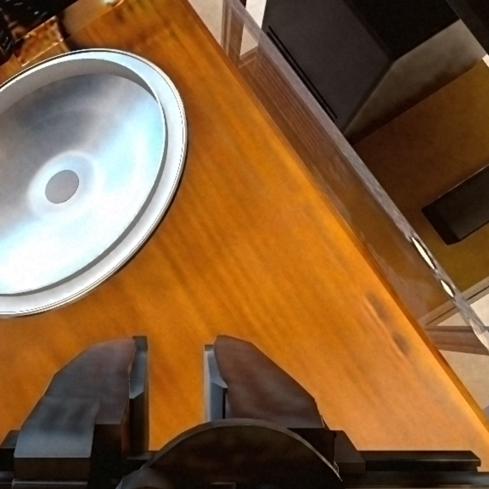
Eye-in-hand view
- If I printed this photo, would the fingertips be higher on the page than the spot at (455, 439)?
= Yes.
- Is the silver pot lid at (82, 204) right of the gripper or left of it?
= left
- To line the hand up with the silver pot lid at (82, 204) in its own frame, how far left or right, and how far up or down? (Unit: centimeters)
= left 3.0 / up 4.1
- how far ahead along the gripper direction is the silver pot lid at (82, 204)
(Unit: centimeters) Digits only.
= 5.0
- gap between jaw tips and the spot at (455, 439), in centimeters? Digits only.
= 10.4
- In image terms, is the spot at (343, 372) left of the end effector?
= No.
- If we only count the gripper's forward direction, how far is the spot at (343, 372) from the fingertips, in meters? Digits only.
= 0.047
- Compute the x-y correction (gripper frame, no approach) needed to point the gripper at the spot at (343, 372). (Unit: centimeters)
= right 5.6 / down 1.5
